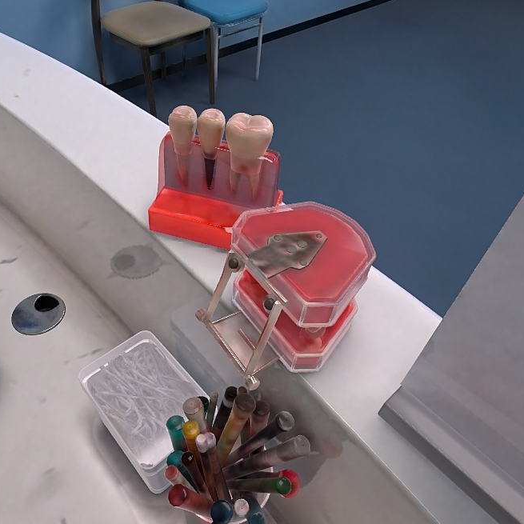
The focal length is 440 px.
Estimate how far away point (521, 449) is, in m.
0.191
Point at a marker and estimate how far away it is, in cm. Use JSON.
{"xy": [193, 410], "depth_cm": 27.8}
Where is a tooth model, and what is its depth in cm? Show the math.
Pixel: (242, 177)
Opposite edges: (208, 244), (230, 117)
Size in pixels = sqrt((230 - 208)^2 + (244 - 117)^2) = 129 px
True size ≈ 9.1 cm
Depth = focal length * true size / size in pixels = 440 * 9.1 / 129 = 31.0 cm
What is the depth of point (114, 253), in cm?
41.7
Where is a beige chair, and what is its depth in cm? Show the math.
Pixel: (149, 40)
Opposite edges: (93, 36), (210, 23)
Size in pixels = sqrt((210 - 93)^2 + (36 - 23)^2) = 118 px
True size ≈ 57.0 cm
Depth = focal length * true size / size in pixels = 440 * 57.0 / 118 = 212.5 cm
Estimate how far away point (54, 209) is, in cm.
49.8
